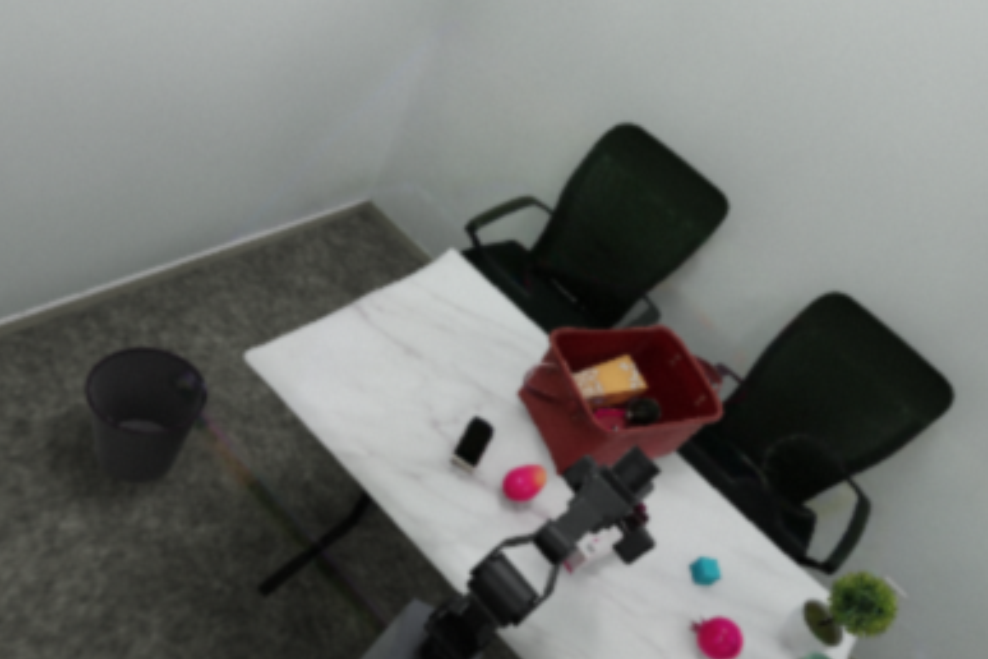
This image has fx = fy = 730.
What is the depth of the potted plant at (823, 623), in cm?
143.0
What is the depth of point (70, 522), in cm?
172.3
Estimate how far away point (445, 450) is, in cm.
140.8
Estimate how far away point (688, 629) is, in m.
1.400
